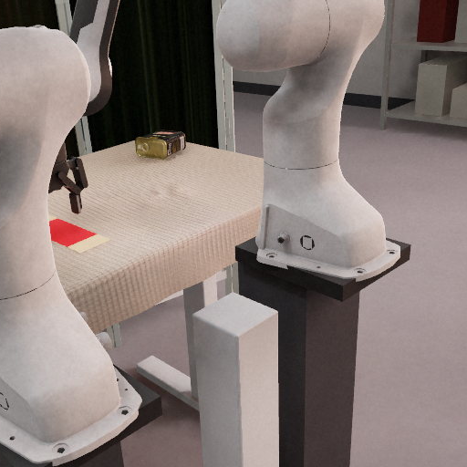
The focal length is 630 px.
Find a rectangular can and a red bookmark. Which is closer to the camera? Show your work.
Rectangular can: pixel (170, 146), depth ≈ 154.1 cm
Red bookmark: pixel (72, 239), depth ≈ 115.9 cm
Comparison: 115.9 < 154.1
Closer: red bookmark
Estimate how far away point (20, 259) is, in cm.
63.4
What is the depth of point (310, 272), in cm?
91.4
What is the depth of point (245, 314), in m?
0.82
